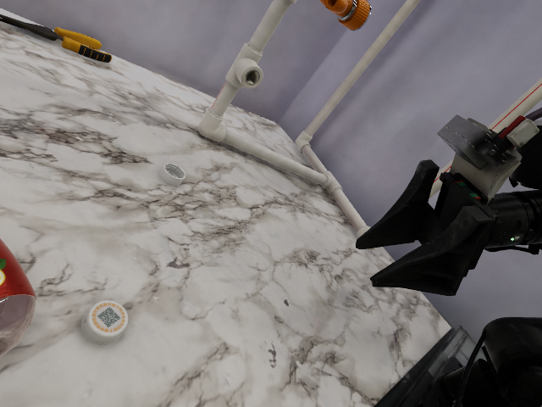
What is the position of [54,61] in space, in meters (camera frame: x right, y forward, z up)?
(-0.322, 0.465, 0.211)

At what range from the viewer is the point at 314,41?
906 mm

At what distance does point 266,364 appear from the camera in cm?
31.4

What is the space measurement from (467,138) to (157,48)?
0.629 metres

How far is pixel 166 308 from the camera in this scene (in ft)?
0.943

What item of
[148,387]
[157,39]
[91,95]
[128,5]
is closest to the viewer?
[148,387]

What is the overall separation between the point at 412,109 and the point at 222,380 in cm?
77.4

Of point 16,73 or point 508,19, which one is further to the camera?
point 508,19

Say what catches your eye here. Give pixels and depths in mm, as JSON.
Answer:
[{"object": "white bottle cap", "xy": [102, 324], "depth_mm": 229}]

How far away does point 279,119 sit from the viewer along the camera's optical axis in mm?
1071

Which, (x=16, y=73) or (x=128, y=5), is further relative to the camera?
(x=128, y=5)

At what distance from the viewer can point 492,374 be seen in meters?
0.433

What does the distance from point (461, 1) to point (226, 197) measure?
73.3 centimetres

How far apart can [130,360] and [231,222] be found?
0.240 meters

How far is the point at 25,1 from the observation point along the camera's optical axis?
19.91 inches

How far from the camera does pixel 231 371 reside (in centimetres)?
28.4

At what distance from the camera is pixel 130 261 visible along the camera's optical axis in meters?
0.299

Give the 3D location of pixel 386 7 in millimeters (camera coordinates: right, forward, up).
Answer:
(304, 872, 520)
